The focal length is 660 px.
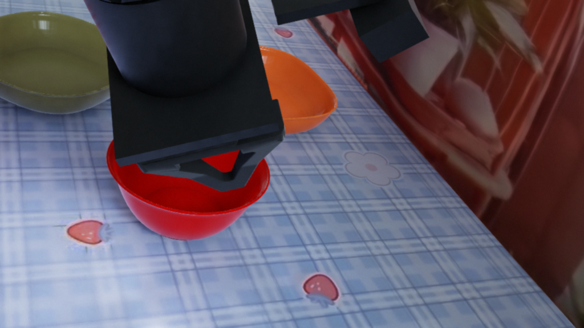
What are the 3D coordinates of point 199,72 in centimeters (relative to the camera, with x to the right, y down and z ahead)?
(-3.6, -3.6, 25.9)

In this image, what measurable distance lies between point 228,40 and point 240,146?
0.050m

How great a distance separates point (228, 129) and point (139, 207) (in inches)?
7.19

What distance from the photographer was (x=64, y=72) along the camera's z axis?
60.2cm

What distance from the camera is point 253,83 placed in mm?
269

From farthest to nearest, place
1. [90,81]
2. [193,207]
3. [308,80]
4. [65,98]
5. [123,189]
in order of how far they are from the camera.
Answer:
[308,80], [90,81], [65,98], [193,207], [123,189]

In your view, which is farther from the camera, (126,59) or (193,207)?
(193,207)

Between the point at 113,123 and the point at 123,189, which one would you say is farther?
the point at 123,189

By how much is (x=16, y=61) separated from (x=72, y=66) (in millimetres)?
48

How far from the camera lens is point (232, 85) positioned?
27.0 centimetres

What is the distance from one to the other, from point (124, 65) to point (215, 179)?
0.097m

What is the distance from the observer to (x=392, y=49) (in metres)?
0.283

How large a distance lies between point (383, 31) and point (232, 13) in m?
0.063

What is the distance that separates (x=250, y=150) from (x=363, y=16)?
0.077 m

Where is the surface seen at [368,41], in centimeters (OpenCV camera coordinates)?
(3.2, -5.1, 27.6)

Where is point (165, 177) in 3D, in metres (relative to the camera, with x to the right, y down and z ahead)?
(-0.095, 0.010, 0.493)

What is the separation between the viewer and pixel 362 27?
0.896 ft

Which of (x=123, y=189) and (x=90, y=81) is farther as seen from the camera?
(x=90, y=81)

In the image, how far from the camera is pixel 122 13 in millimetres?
228

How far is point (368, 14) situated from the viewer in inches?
10.80

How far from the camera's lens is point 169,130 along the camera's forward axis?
26.1 centimetres

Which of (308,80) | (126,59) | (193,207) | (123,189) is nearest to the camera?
(126,59)

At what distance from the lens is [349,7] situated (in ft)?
0.893
